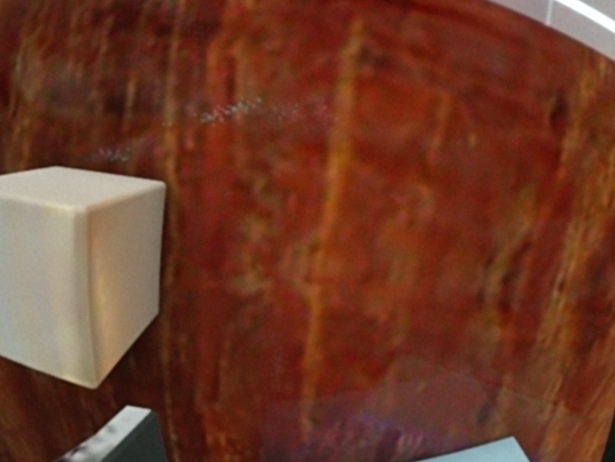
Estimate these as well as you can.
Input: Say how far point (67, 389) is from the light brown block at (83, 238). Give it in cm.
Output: 13.3 centimeters
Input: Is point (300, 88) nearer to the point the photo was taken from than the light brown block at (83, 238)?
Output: nope
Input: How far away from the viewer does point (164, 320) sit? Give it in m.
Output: 0.159 meters
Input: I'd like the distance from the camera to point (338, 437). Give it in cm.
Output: 17.1 centimeters
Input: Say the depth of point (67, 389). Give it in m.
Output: 0.168 meters
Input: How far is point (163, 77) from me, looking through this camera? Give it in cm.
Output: 13.7 centimeters
